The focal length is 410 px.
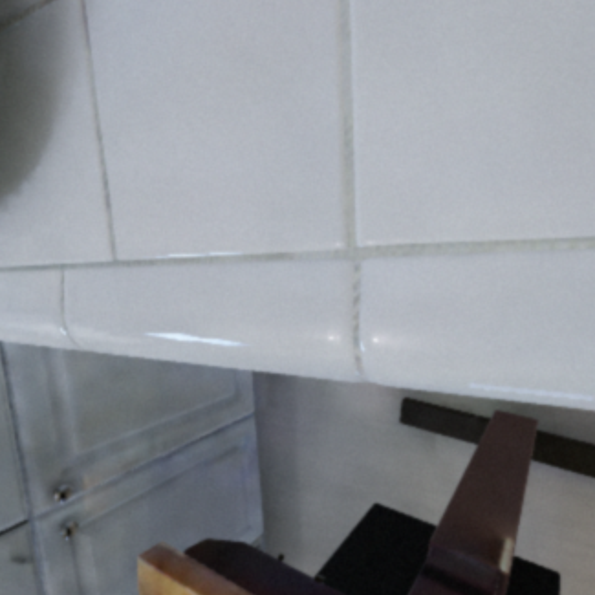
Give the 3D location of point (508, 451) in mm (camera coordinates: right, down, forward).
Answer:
(398, 291, 696)

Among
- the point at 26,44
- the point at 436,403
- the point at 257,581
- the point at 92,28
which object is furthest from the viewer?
the point at 436,403

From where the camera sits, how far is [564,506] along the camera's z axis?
863 mm

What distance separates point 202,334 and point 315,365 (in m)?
0.049

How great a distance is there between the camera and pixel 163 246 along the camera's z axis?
0.553 feet

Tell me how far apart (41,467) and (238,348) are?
2.751ft

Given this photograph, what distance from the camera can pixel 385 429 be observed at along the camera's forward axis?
3.700 feet

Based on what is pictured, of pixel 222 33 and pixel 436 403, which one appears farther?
pixel 436 403

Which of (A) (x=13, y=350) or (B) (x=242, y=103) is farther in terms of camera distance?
(A) (x=13, y=350)

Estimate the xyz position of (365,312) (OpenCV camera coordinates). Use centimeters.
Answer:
(2.1, 0.5, 11.9)

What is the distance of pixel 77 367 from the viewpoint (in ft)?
2.811

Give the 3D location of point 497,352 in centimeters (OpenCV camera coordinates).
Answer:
(5.1, 1.4, 9.7)

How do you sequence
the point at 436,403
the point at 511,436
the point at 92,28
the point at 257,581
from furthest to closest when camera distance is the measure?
the point at 436,403, the point at 511,436, the point at 257,581, the point at 92,28

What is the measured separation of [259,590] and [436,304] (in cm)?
39.9

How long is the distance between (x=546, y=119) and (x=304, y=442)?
1314mm

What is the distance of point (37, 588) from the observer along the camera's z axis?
776mm

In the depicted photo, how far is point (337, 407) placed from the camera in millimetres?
1216

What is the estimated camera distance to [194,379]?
1.088 m

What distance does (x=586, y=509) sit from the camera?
0.837m

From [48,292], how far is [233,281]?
0.118 meters

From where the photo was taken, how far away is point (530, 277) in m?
0.094

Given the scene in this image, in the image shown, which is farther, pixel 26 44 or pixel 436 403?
pixel 436 403

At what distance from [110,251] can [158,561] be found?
1.217ft
